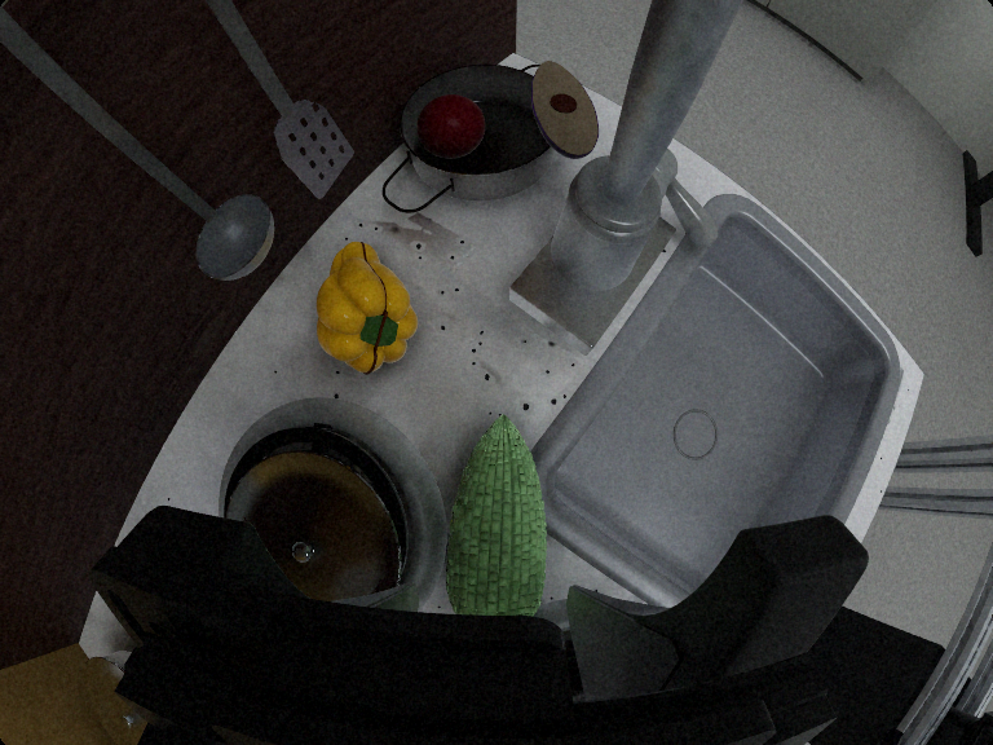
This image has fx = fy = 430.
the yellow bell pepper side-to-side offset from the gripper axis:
Left by 5 cm.
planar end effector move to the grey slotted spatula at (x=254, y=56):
Left by 8 cm / up by 20 cm.
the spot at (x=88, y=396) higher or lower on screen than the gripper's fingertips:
Higher.
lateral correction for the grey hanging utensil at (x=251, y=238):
Left.
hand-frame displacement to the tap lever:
Right by 11 cm / up by 13 cm / forward by 10 cm.
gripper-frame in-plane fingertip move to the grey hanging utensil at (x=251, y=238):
Left by 11 cm / up by 13 cm.
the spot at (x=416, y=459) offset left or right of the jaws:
Left by 4 cm.
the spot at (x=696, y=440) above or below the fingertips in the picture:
Above.
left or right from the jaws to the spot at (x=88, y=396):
Left.
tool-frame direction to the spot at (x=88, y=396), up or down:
Up.
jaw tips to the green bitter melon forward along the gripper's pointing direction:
3 cm.
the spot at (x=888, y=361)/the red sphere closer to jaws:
The red sphere.
